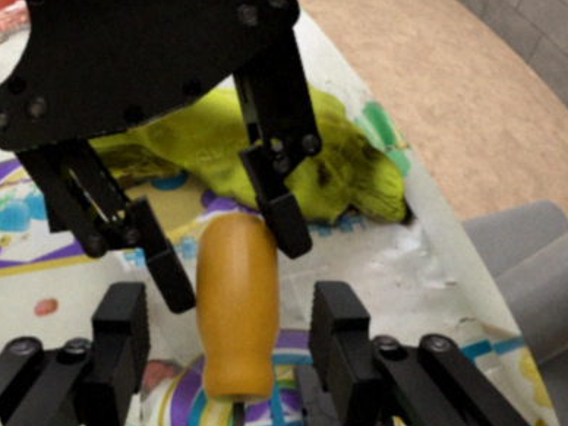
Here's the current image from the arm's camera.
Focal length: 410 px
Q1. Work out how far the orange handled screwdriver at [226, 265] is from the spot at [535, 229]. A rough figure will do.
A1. I get 0.87 m.

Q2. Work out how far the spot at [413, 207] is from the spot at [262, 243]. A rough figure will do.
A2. I get 0.23 m.

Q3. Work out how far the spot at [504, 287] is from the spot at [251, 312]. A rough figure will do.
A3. I get 0.66 m.

